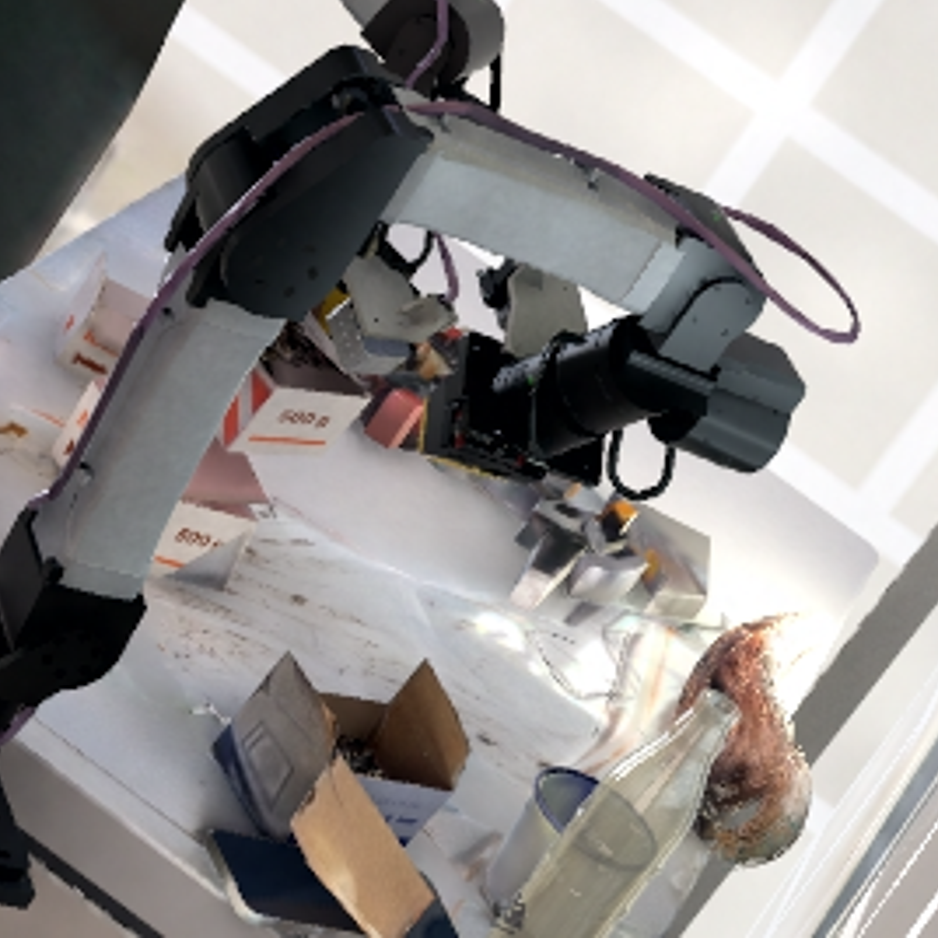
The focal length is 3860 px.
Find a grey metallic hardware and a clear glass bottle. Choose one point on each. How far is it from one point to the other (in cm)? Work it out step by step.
Grey metallic hardware: at (607, 565), depth ≈ 279.7 cm
Clear glass bottle: at (600, 831), depth ≈ 220.5 cm
Difference in the image plane ≈ 12.8 cm
Depth difference = 279.7 − 220.5 = 59.2 cm
Total distance = √(difference in the image plane² + depth difference²) = √(12.8² + 59.2²) = 60.6 cm
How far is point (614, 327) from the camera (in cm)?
209.5
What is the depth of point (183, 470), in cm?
204.8
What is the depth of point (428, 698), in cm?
235.5
